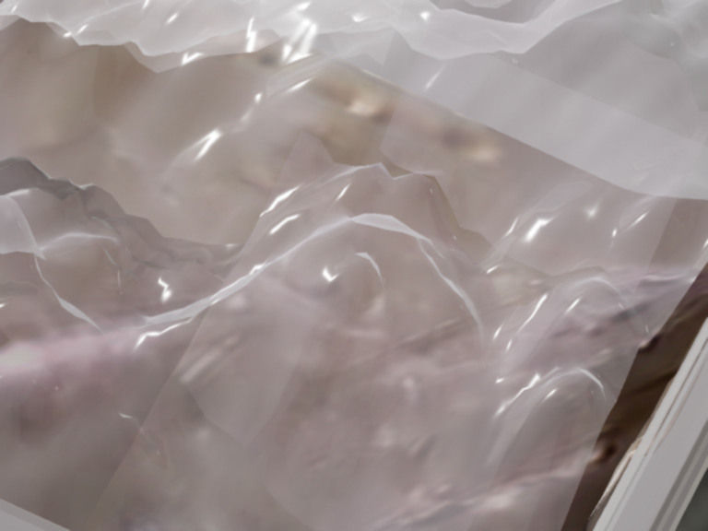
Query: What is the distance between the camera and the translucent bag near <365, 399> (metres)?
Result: 0.569 metres
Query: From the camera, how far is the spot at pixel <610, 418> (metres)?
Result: 0.603 metres
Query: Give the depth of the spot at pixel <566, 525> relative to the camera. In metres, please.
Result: 0.589 metres
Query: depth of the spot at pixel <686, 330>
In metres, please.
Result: 0.613 metres
